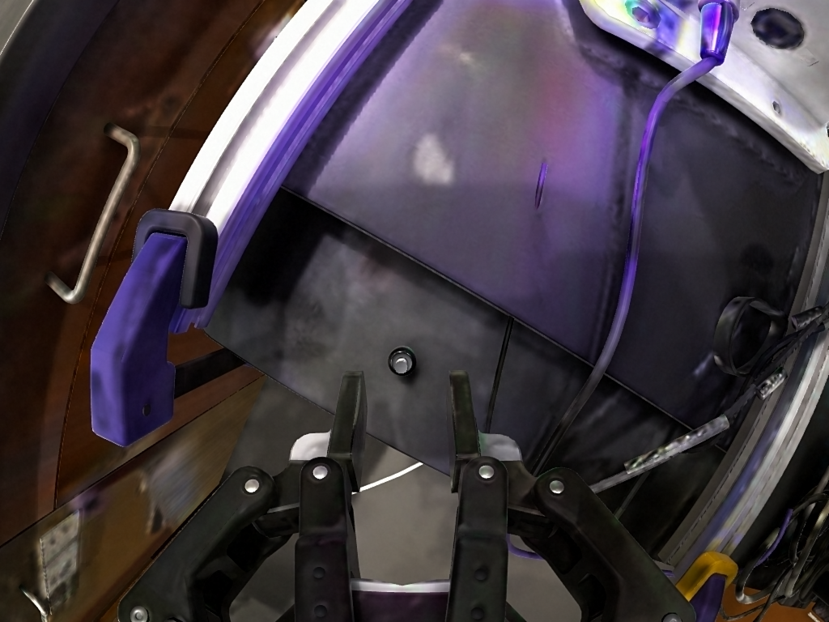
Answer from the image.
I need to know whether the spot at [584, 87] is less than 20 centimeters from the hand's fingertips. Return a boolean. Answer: True
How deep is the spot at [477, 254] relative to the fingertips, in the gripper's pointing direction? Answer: 3.1 centimeters
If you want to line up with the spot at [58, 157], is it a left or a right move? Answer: Left
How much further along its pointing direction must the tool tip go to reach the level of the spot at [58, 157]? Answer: 5.9 centimeters
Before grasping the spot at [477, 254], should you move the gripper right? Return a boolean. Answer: True
